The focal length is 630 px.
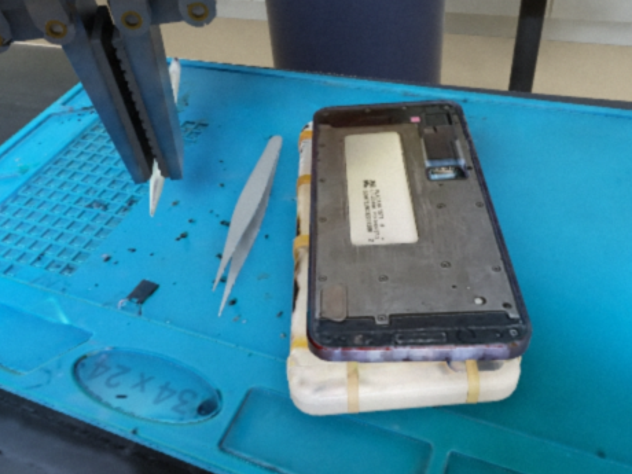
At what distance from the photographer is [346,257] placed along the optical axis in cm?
22.7

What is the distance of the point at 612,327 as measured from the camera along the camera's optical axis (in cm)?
21.8

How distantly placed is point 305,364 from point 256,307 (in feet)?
0.15

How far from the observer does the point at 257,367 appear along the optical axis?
8.41 inches

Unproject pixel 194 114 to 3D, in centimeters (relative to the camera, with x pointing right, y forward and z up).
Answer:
(-6.8, 34.7, 6.8)

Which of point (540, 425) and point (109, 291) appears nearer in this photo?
point (540, 425)

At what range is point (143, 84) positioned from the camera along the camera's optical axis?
0.665ft

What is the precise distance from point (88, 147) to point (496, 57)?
5.973 feet

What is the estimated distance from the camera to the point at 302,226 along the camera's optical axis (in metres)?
0.25

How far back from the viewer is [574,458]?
182 mm

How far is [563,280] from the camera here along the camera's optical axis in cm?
23.6

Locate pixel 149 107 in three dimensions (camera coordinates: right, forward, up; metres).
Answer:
(-0.057, 0.210, 0.044)

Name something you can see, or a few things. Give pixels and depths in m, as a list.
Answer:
- white banded phone (367, 393): 0.191 m
- open phone (395, 297): 0.211 m
- white stick (155, 179): 0.235 m
- silver metal tweezers (260, 186): 0.277 m

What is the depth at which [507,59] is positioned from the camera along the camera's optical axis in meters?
1.93

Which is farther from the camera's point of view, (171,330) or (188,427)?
(171,330)

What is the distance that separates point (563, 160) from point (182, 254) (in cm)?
17.5

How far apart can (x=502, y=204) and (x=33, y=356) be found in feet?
0.65

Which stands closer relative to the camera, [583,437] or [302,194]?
[583,437]
